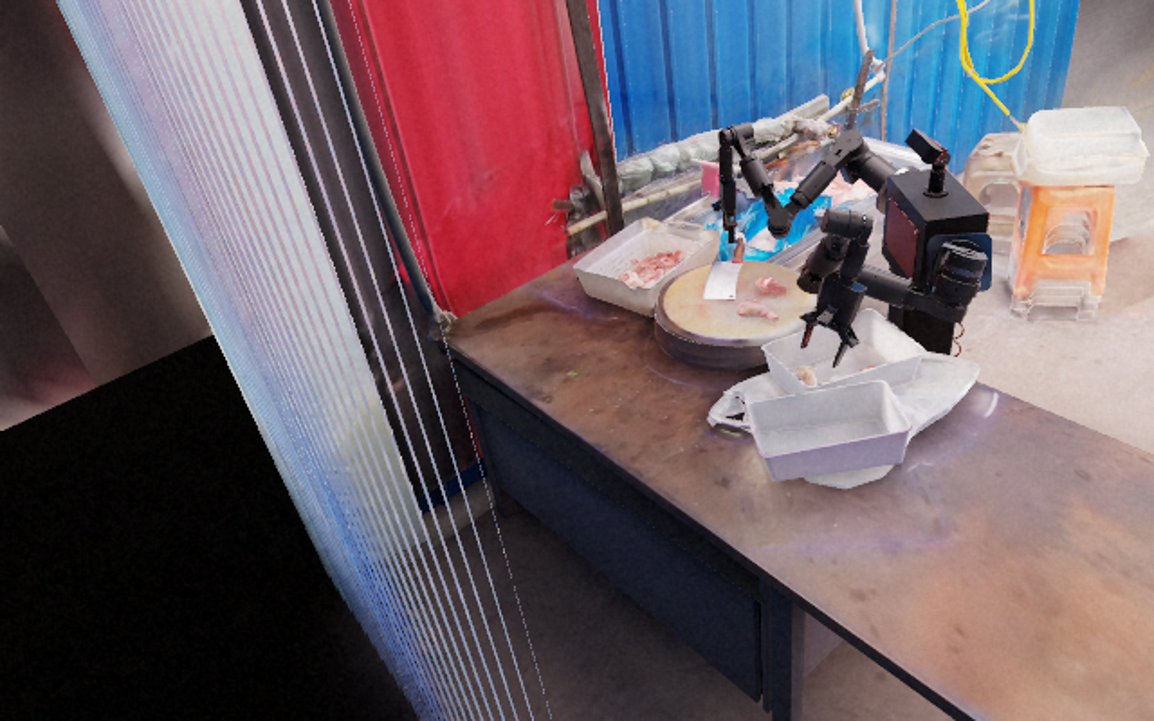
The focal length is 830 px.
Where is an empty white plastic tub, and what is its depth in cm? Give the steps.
Location: (812, 429)
Opposite edges: (755, 443), (908, 418)
Apparent span = √((908 - 755)² + (443 - 418)²) = 155 px
Real span ≈ 34.1 cm
Distance from the camera = focal length · real span / apparent span = 830 · 34.1 / 155 = 182.6 cm
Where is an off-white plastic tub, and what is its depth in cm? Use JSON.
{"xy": [613, 291], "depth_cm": 253.1}
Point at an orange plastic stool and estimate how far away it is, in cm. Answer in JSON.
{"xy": [1077, 217], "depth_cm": 332.5}
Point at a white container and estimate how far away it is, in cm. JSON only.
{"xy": [1122, 168], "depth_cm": 318.4}
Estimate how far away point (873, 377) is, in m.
2.018
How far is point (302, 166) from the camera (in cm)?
229.3
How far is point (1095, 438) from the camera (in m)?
1.850
